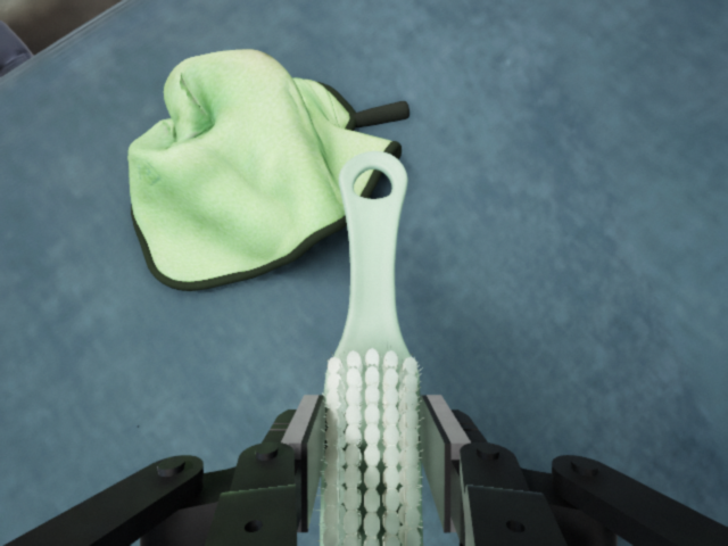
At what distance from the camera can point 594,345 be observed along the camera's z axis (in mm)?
255

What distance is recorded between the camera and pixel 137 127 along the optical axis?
32.5 cm

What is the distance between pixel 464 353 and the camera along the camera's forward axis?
258 mm

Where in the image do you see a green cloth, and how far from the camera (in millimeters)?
[259,145], 238 millimeters

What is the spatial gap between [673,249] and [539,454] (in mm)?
180

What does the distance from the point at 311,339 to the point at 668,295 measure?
0.258 meters

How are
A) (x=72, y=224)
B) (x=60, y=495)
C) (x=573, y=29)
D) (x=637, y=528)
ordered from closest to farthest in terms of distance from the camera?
(x=637, y=528)
(x=60, y=495)
(x=72, y=224)
(x=573, y=29)

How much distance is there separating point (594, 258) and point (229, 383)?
0.921 ft

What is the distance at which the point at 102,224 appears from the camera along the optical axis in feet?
0.984

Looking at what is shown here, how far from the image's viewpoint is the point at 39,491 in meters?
0.246

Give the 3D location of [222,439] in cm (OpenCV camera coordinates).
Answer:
(-9.6, 11.3, 25.0)

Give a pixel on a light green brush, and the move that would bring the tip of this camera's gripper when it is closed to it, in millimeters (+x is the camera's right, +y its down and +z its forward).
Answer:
[373,485], offset (0, 12, -10)

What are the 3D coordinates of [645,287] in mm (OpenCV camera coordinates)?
(203, 10, 265)

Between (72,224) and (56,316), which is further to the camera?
(72,224)

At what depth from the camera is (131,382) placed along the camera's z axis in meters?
0.263

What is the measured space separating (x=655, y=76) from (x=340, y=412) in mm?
386

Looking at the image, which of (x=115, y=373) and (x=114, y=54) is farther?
(x=114, y=54)

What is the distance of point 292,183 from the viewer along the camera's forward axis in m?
0.239

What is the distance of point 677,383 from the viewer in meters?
0.246
